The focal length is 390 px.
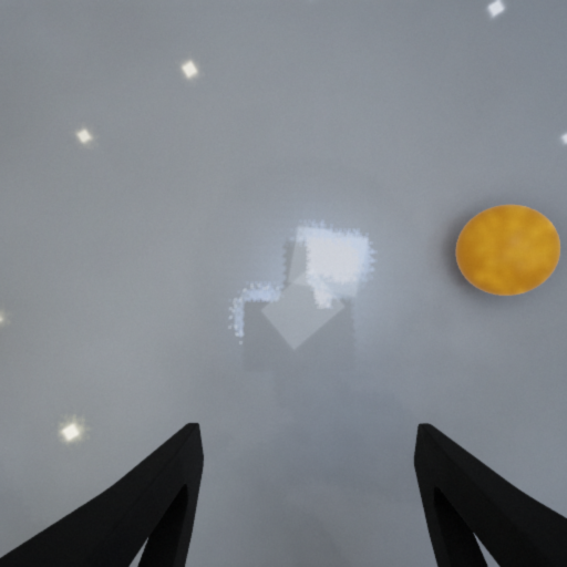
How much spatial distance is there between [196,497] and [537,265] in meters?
0.150

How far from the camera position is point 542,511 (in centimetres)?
6.2

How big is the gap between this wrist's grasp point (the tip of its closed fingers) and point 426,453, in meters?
0.030

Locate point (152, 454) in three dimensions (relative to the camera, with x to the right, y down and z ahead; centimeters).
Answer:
(-2.8, 3.7, 8.3)

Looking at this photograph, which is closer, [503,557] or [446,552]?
[503,557]

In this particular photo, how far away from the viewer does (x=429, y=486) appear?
9.3 cm

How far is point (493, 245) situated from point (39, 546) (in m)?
0.168

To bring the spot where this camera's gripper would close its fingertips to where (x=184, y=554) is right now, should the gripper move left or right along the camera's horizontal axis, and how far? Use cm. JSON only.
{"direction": "left", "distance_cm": 3.0}

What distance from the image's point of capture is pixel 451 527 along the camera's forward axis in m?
0.086

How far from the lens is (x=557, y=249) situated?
157 mm

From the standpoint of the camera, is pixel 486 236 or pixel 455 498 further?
pixel 486 236

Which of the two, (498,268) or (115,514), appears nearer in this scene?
(115,514)

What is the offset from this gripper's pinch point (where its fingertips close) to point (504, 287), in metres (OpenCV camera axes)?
(0.087, -0.041, 0.059)

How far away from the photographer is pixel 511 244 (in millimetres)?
155

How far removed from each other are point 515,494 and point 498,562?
1.1cm

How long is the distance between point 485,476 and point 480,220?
0.123 metres

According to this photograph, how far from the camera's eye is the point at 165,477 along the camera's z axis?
0.257 ft

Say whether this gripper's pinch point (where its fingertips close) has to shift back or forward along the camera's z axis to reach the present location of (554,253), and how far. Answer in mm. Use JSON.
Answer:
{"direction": "forward", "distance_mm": 51}

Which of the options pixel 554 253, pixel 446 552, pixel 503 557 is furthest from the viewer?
pixel 554 253

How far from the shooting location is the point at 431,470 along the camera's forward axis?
9.1 cm

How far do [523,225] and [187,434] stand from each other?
5.81 inches

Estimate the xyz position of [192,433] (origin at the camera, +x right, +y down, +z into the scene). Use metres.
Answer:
(-0.023, 0.037, 0.096)

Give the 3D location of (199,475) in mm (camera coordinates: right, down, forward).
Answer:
(-22, 51, 103)

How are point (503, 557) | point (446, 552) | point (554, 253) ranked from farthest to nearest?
point (554, 253) → point (446, 552) → point (503, 557)

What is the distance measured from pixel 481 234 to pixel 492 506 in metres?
0.124

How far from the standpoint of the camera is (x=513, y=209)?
0.529 ft

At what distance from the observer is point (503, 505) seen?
0.207 feet
